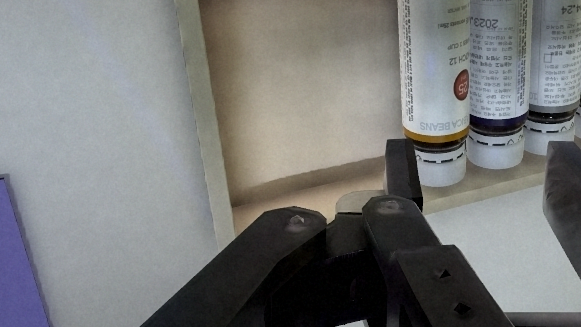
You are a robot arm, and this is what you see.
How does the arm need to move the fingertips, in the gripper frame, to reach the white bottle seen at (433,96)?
0.007 m left, 0.008 m up and 0.041 m forward.
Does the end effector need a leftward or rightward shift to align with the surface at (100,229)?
Left.
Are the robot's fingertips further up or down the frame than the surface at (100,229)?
Up.
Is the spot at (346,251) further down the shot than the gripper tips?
Yes.
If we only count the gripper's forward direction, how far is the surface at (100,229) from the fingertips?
0.028 m.
